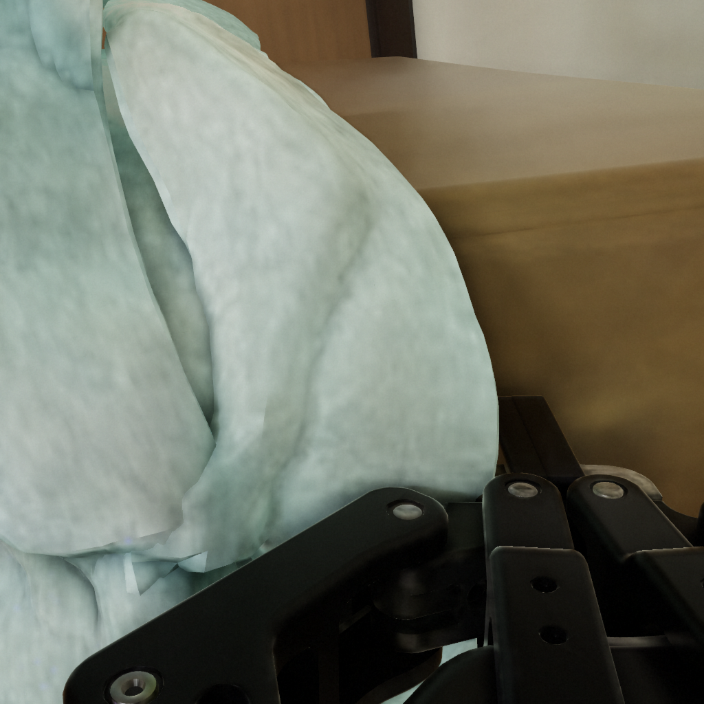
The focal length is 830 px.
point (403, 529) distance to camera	11.5 cm.
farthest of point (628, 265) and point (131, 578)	Point (628, 265).
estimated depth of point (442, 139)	23.2 cm.
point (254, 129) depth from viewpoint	12.4 cm.
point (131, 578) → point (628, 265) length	12.0 cm.
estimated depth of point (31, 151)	11.4 cm.
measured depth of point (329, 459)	12.4 cm.
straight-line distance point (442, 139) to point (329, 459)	13.5 cm.
